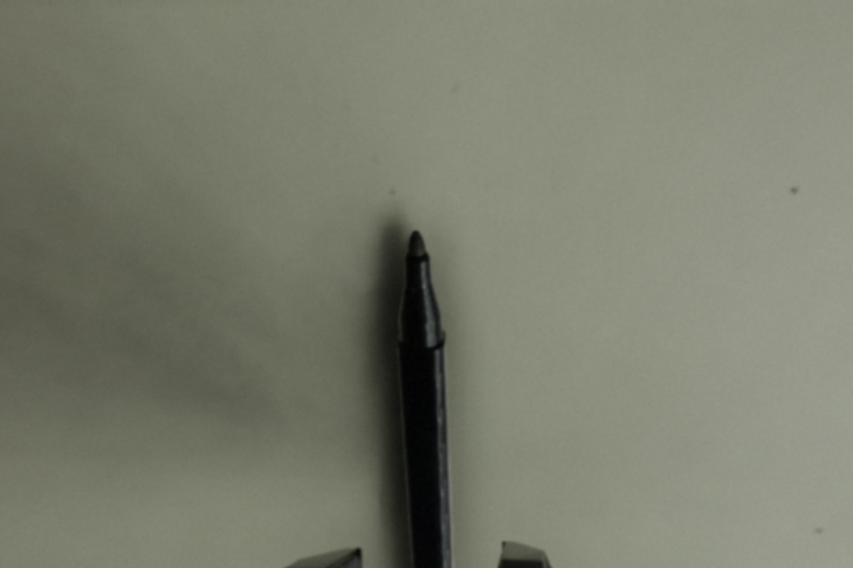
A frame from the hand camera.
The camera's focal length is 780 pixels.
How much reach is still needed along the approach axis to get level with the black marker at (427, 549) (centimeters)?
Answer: It's 1.6 centimeters.
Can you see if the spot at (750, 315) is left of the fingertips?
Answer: no
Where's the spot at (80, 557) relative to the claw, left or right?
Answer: Left, I think.
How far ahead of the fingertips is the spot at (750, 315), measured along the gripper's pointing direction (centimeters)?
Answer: 1.2 centimeters more.
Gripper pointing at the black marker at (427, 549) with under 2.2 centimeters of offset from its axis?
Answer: yes
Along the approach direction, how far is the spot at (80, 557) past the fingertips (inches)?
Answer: Approximately 1.1 inches.
